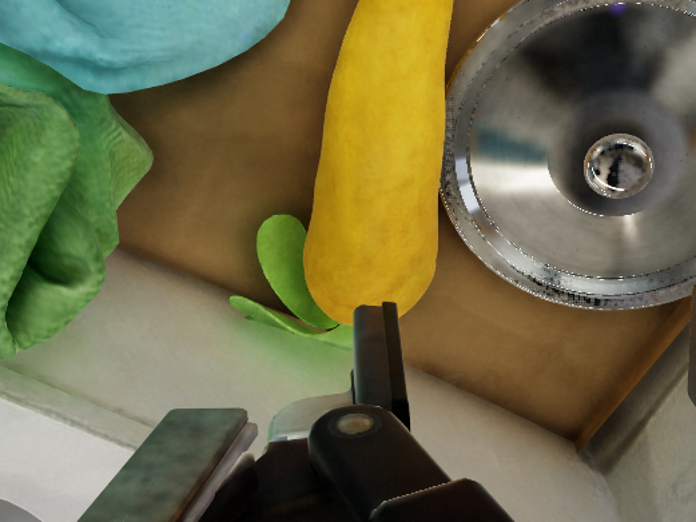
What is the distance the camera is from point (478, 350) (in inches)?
12.66

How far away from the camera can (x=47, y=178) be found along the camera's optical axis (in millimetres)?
208

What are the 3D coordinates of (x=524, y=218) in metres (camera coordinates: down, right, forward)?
(-0.012, 0.051, 0.287)

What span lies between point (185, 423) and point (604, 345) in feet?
0.71

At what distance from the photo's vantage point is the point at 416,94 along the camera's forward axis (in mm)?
249

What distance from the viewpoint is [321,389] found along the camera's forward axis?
29.2cm

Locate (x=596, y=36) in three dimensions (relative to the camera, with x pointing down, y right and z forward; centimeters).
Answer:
(-5.8, 6.5, 26.0)

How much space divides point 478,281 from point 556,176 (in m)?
0.04

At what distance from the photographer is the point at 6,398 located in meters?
0.22

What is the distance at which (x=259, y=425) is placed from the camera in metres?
0.26

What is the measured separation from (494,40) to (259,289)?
110mm

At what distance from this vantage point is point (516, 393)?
32.9 cm

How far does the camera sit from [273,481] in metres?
0.12

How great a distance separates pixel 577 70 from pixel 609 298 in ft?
0.23

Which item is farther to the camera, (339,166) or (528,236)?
(528,236)

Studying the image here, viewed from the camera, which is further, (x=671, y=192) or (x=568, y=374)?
(x=568, y=374)
